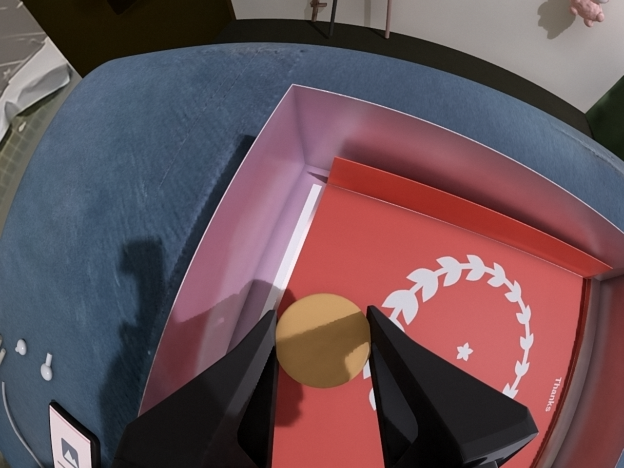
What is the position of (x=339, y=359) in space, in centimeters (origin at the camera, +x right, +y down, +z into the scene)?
(1.0, 4.8, 9.6)

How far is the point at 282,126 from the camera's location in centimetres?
14.3

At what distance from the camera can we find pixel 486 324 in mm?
154

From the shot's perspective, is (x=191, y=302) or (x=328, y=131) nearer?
(x=191, y=302)

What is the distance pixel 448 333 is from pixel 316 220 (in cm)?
11.9

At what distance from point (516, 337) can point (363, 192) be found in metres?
0.159

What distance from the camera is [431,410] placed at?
0.140ft

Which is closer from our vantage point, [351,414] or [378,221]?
[351,414]

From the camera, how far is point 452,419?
37 millimetres

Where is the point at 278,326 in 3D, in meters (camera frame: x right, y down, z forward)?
(-0.013, 0.036, 0.101)

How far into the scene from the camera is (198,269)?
113mm

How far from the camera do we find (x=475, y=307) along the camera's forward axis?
0.521 feet

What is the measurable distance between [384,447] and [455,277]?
127mm

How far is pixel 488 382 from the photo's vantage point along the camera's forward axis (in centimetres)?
14.2

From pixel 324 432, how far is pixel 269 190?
0.516 ft

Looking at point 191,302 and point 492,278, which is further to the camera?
point 492,278

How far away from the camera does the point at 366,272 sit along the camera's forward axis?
171 millimetres
